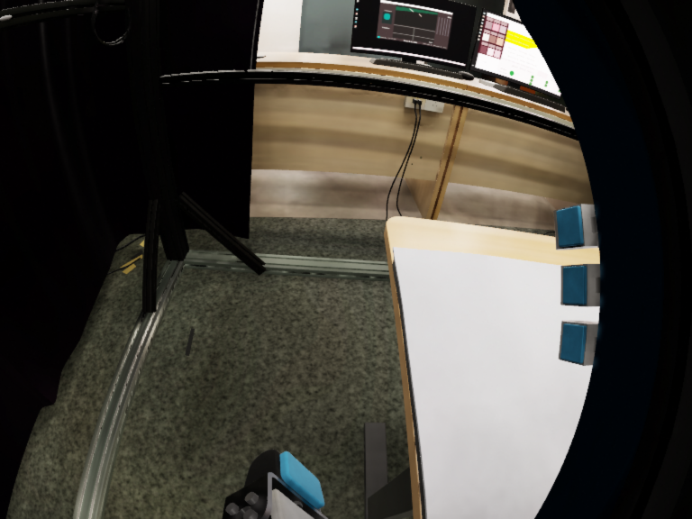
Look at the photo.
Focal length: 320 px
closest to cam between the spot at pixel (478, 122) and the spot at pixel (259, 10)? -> the spot at pixel (259, 10)
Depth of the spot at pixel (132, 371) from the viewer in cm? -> 80.3 cm
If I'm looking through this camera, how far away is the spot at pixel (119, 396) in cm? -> 73.2 cm
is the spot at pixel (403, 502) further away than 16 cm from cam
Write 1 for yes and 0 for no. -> 1
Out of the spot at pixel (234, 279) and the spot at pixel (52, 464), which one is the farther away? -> the spot at pixel (234, 279)
